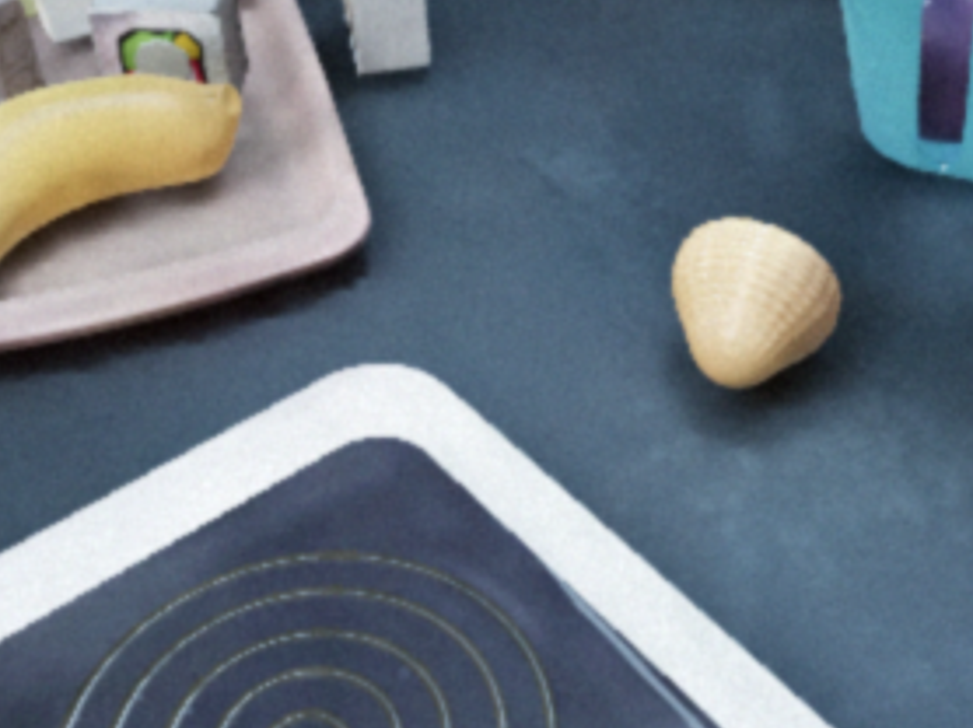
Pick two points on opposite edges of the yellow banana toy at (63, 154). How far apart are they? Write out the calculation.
True size ~ 3.2 cm
Edges: (33, 91), (86, 202)
Size in the image = sqrt((86 - 33)**2 + (202 - 91)**2) = 123 px
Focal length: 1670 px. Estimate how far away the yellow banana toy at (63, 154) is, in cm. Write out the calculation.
Depth = focal length * true size / size in the image = 1670 * 3.2 / 123 = 43.4 cm
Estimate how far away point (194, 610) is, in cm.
31.9
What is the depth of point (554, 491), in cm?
34.2
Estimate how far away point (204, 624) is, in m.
0.316
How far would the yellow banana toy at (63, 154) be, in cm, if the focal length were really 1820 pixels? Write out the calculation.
Depth = focal length * true size / size in the image = 1820 * 3.2 / 123 = 47.3 cm
